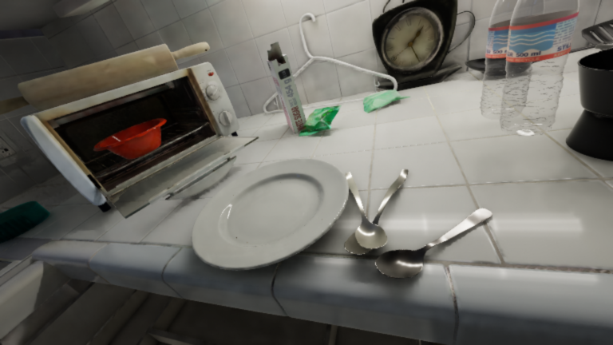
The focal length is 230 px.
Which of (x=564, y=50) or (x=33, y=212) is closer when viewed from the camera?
(x=564, y=50)

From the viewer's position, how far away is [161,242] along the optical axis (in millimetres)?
339

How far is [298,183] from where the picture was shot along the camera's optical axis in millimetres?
355

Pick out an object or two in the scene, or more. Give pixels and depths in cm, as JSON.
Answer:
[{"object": "toaster oven", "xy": [188, 143], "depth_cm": 67.3}, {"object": "white plate", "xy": [318, 189], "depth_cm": 32.4}, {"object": "black dial instrument", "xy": [409, 35], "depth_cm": 54.3}, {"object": "green wrapper", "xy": [376, 102], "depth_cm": 55.6}, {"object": "metal spoon", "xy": [414, 259], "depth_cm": 20.8}, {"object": "white clothes hanger", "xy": [394, 82], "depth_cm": 59.3}]

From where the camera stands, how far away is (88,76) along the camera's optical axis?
1.526 ft

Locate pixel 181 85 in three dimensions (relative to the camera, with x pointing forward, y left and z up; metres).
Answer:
(0.591, 0.317, 0.220)

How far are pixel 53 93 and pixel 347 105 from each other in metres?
0.63

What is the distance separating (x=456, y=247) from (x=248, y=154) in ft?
1.43

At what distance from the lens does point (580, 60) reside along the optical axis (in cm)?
25.2

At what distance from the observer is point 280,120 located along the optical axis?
70.1 cm

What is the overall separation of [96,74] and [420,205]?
63.5 centimetres

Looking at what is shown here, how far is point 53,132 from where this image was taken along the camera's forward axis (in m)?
0.40

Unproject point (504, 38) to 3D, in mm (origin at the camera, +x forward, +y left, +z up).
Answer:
(311, -264, 178)

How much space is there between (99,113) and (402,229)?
670mm

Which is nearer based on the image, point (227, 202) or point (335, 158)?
point (227, 202)

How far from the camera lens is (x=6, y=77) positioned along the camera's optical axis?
80.3 cm

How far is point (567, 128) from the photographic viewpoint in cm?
30.6

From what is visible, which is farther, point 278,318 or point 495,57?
point 278,318
